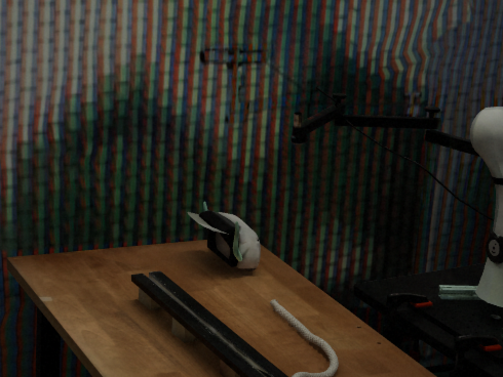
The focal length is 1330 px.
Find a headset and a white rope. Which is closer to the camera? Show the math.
Headset: at (235, 253), depth ≈ 287.1 cm
White rope: at (334, 362), depth ≈ 247.1 cm
Compare the depths: 247.1 < 287.1
Closer to the camera: white rope
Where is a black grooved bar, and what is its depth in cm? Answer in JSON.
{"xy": [190, 319], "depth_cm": 252.5}
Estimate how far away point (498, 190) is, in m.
2.638
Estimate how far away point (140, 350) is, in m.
2.518
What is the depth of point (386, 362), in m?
2.517
